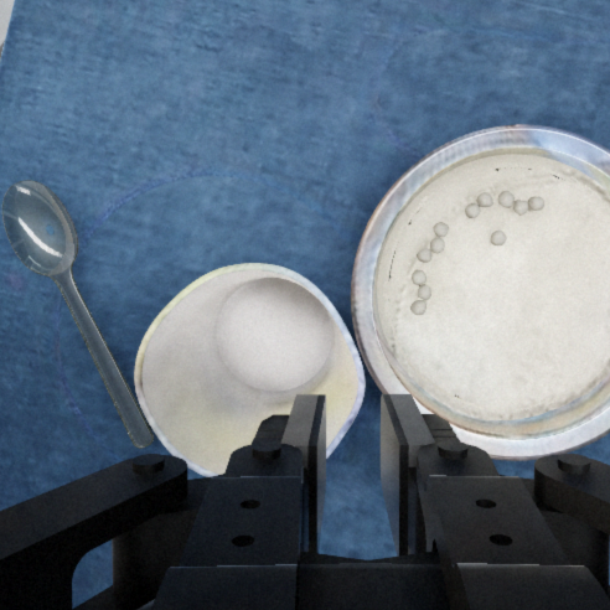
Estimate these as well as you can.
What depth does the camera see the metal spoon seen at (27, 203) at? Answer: Around 12.2 inches.
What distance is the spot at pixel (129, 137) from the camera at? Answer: Around 12.0 inches.
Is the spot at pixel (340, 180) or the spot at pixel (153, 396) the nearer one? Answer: The spot at pixel (153, 396).
